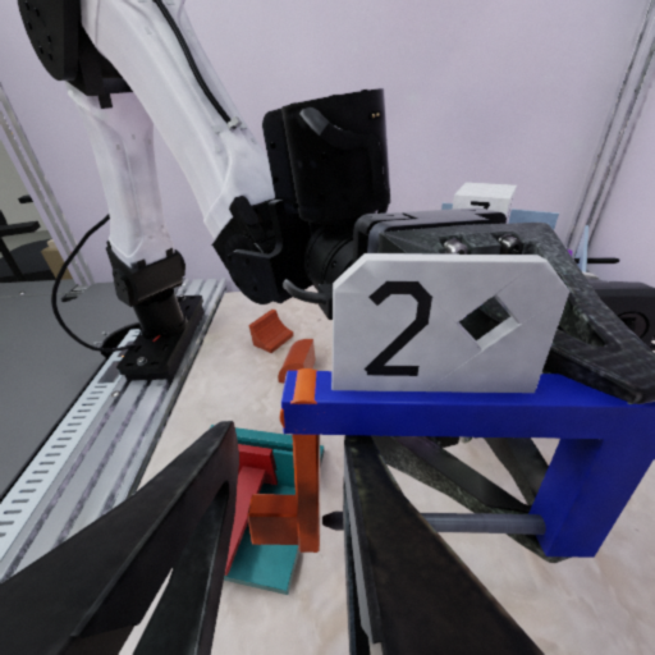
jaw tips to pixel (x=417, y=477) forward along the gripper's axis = 0.9 inches
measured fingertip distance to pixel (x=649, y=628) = 13.6 inches
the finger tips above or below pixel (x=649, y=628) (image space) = above
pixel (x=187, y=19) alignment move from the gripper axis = left 3.6 inches / up 5.8 inches
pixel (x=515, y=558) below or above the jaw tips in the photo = below
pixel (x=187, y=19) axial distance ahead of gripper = 10.4 inches
